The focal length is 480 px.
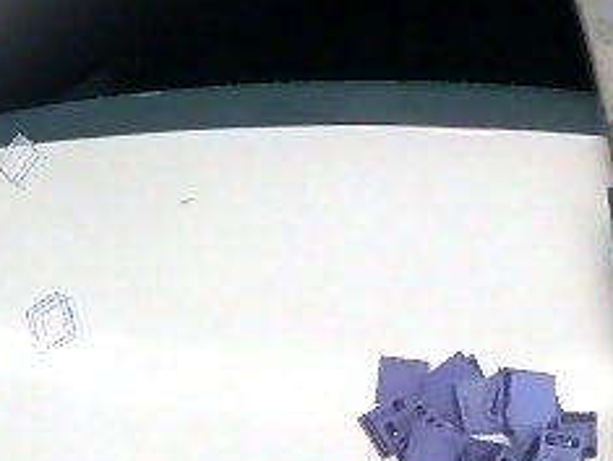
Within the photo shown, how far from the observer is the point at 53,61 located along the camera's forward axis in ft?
1.49

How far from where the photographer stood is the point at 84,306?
1.134 ft

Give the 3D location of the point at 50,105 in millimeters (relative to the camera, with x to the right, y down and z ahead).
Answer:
(-256, -122, 422)

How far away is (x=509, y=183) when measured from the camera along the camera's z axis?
0.32 m

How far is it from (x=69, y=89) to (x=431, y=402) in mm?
432

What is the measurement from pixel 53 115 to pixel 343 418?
14.76 inches

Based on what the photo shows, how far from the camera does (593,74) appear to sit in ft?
1.10

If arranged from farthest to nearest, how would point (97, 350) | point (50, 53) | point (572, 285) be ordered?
point (50, 53) > point (97, 350) > point (572, 285)

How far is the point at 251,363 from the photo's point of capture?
310 millimetres

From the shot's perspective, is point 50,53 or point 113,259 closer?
point 113,259

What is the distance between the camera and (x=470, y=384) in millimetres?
279

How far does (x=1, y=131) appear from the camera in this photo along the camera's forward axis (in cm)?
42.6

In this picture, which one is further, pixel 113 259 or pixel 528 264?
pixel 113 259

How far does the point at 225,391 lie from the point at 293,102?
0.22 metres

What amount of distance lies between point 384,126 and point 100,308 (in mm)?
255

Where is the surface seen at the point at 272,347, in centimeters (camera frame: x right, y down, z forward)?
(-2.3, 7.7, 31.1)

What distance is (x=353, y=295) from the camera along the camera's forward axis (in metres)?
0.31

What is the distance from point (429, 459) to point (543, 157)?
9.00 inches

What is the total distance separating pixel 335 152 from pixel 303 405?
17.9 centimetres

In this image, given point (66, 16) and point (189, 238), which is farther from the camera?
point (66, 16)

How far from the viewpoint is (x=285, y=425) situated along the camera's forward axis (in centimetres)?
29.3

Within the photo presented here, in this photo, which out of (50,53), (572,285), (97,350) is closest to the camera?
(572,285)

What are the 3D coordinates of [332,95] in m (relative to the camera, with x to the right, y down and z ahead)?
(0.019, -0.106, 0.367)
